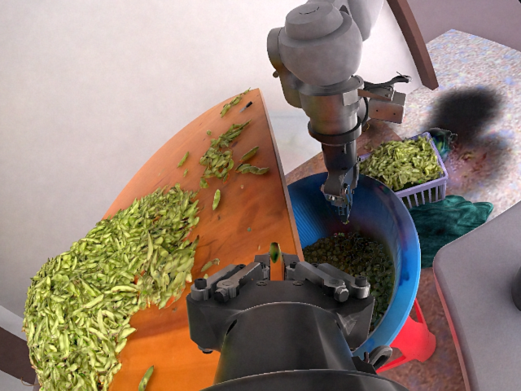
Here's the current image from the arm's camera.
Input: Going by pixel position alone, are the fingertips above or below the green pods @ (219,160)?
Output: The fingertips appear below the green pods @ (219,160) in the picture.
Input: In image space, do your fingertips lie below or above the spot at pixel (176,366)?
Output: In the 2D image, the fingertips are above the spot at pixel (176,366).
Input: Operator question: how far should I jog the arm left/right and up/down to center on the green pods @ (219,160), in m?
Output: Adjust 0.097 m left and 0.102 m up.
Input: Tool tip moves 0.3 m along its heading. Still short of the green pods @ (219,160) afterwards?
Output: no
